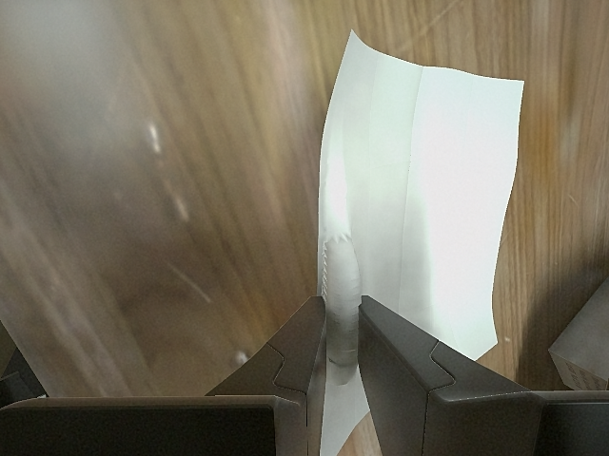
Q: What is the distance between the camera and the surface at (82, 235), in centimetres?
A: 11.4
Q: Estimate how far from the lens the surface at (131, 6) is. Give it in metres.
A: 0.105
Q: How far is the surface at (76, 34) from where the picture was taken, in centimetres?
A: 10.1
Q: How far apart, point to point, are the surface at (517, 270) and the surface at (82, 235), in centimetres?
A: 22.7
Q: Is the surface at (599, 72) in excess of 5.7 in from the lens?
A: Yes
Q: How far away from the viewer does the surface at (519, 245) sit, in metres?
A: 0.213
